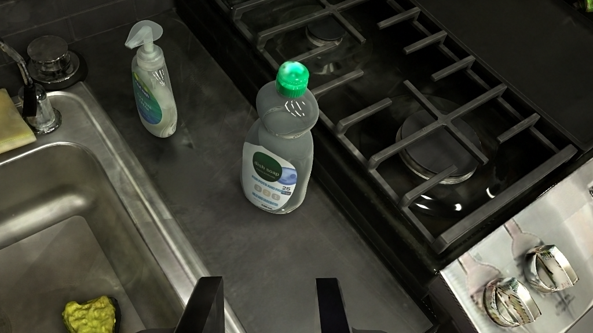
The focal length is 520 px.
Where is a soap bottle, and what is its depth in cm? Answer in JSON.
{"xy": [281, 156], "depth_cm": 55.1}
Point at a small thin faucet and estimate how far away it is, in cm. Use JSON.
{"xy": [26, 110], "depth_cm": 61.3}
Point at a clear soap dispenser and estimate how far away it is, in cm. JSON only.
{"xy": [153, 98], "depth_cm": 63.1}
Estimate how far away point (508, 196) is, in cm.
59.8
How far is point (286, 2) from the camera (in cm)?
81.9
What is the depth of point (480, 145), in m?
0.675
